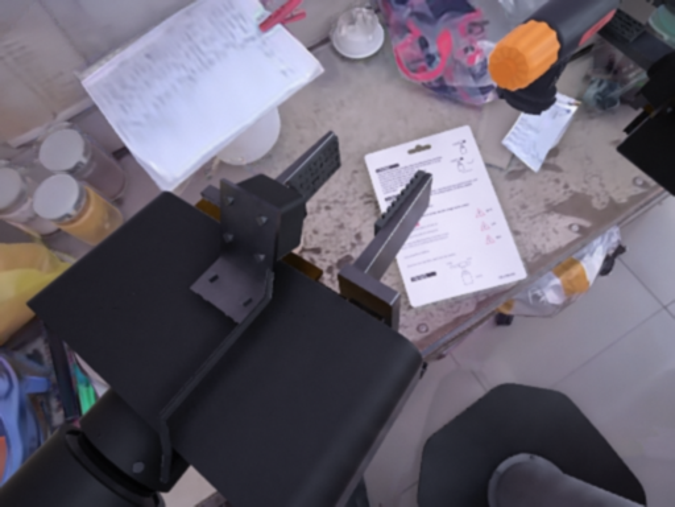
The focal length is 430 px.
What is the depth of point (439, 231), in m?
0.509
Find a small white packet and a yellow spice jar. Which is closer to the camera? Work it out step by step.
Small white packet: pixel (534, 136), depth ≈ 54.3 cm
Yellow spice jar: pixel (79, 225), depth ≈ 49.2 cm
Depths: 49.2 < 54.3
Answer: yellow spice jar
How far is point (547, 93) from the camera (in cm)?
26.4
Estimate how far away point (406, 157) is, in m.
0.540
